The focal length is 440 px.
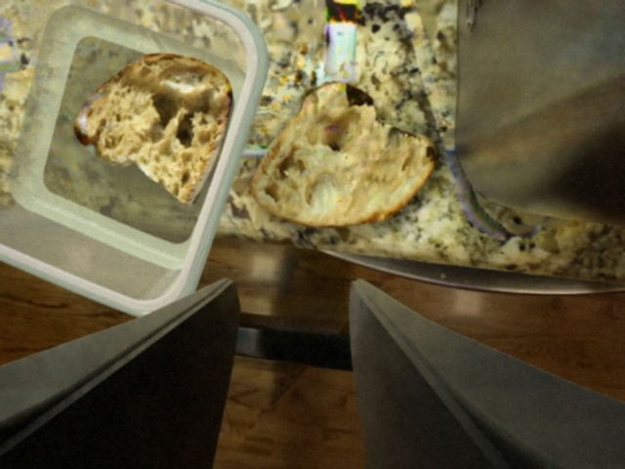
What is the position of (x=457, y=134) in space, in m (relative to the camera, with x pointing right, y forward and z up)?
(0.079, 0.241, 0.055)

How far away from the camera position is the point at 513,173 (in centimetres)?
17.2

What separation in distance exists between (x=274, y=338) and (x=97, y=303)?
55.7 cm

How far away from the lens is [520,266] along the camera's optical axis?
0.268 m

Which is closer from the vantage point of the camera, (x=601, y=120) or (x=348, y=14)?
(x=601, y=120)

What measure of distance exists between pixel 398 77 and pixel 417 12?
0.125ft

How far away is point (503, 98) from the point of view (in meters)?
0.171

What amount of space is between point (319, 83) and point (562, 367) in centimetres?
119.8

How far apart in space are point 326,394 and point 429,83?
1.119 metres

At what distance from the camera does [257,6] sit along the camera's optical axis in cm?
26.7

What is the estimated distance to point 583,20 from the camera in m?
0.109

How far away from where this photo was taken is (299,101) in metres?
0.261

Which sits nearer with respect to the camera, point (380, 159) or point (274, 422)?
point (380, 159)

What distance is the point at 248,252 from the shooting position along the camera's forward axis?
1223 mm

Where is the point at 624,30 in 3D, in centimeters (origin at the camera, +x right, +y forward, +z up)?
(6.5, 9.2, 4.3)

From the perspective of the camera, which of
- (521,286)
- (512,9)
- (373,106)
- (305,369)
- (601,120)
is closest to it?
(601,120)

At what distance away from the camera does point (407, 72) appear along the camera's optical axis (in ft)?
0.859
